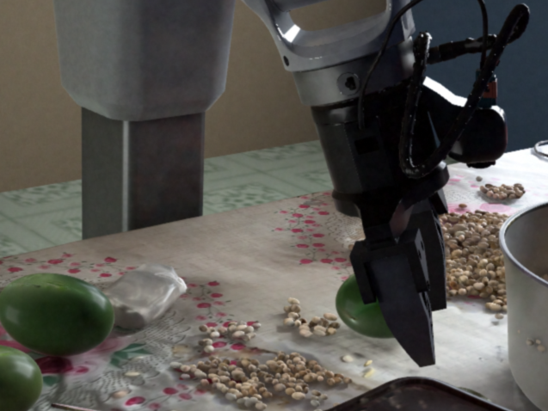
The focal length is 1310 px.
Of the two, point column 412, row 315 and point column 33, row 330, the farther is point column 33, row 330.
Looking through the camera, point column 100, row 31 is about 126.8 cm away.
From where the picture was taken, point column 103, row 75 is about 128.4 cm away.
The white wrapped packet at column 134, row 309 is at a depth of 106.3 cm.
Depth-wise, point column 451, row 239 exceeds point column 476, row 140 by 49.3 cm.
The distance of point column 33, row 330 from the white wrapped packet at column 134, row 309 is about 11.0 cm.
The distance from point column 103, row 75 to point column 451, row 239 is 37.4 cm.
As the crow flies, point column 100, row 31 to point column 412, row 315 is 61.1 cm.
